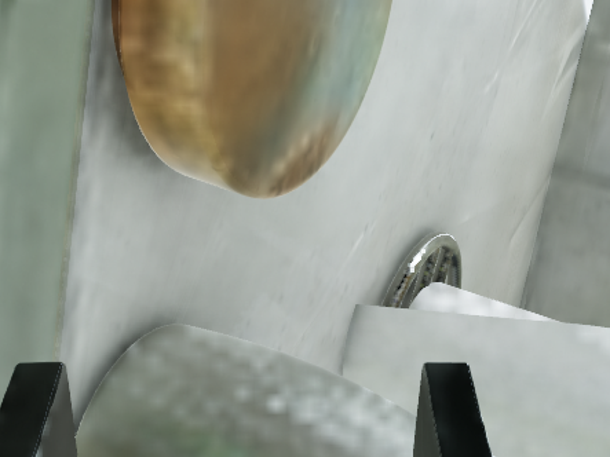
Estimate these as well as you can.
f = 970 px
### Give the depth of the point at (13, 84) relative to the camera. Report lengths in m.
around 0.274 metres

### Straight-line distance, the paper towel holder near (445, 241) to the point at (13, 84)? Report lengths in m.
around 0.346 metres

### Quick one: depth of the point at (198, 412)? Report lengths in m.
around 0.288 metres

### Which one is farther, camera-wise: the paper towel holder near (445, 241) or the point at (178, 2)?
the paper towel holder near (445, 241)

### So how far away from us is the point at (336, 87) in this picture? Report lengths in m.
around 0.312 metres

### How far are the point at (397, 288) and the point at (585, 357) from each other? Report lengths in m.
around 0.104 metres

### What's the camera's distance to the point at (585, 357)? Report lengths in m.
around 0.483 metres

